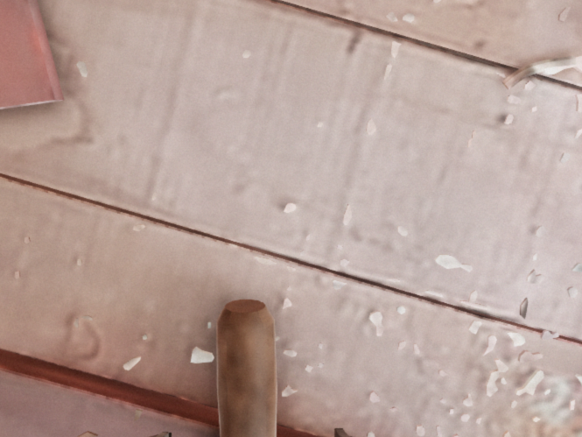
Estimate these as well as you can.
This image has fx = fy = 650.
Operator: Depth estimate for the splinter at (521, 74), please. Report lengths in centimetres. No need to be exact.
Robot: 23 centimetres
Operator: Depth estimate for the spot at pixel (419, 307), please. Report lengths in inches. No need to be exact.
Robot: 10 inches
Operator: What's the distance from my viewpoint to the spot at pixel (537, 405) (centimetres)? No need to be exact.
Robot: 26 centimetres
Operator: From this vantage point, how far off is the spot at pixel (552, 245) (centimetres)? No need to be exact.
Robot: 25 centimetres
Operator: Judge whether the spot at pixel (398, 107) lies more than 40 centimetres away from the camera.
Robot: no
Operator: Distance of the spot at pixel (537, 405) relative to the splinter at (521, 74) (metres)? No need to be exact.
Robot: 0.12 metres
